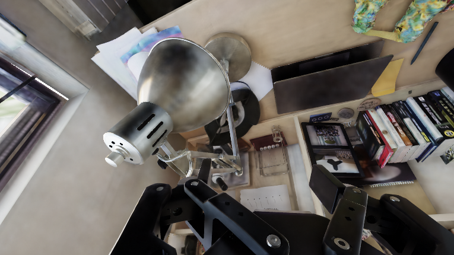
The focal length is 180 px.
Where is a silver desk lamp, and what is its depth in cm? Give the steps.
Location: (181, 80)
Opposite edges: (171, 168), (182, 38)
Size in the image = sqrt((182 - 171)^2 + (168 - 38)^2) = 130 px
True size ≈ 18.2 cm
Depth = focal length * true size / size in the image = 180 * 18.2 / 130 = 25.2 cm
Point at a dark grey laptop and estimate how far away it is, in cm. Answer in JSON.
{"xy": [324, 76], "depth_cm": 61.5}
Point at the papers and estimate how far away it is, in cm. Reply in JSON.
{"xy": [110, 50], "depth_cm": 62.5}
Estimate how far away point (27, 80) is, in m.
0.67
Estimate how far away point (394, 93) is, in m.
0.75
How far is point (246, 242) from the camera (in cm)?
7.2
